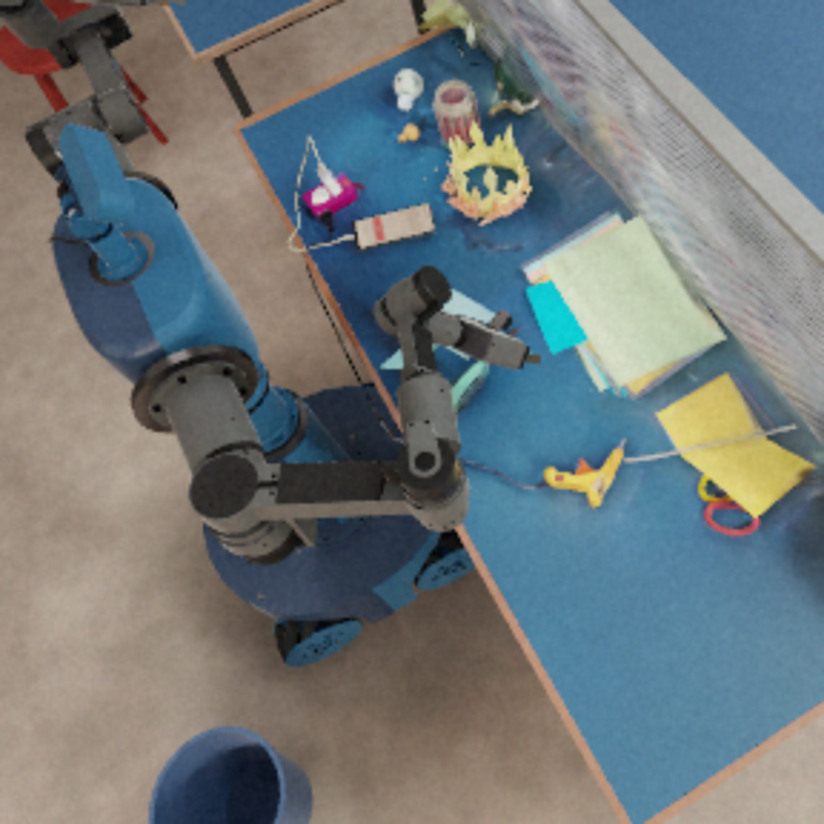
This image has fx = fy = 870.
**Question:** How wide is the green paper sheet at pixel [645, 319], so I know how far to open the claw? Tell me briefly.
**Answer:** Maybe 0.21 metres.

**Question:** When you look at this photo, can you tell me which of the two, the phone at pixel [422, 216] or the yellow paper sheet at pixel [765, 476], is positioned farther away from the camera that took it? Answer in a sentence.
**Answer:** The phone is farther.

